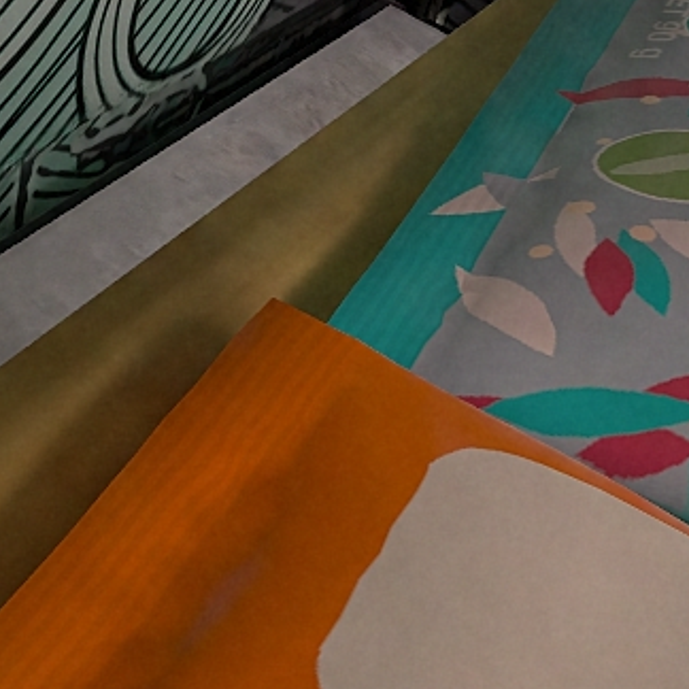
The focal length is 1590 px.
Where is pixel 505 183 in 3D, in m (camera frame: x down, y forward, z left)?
(-0.020, 0.196, -0.020)

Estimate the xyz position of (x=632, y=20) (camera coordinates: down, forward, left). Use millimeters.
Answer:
(-48, 237, -43)

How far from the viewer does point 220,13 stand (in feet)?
1.93

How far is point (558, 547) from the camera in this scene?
0.446ft

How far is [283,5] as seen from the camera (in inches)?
25.04

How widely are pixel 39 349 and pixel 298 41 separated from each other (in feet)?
1.72

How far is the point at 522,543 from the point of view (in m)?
0.14

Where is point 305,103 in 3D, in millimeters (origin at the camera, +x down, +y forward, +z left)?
(-83, 550, 13)

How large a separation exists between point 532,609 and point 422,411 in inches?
1.21

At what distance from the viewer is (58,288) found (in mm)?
440

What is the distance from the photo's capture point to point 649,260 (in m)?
0.18

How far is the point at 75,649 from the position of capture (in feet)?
0.40

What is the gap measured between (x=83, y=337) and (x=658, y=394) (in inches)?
2.36

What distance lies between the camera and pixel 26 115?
50.1 cm

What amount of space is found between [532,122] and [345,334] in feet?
0.20

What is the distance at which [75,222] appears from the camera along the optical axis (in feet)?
1.52

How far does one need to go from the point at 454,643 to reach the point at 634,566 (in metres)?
0.02
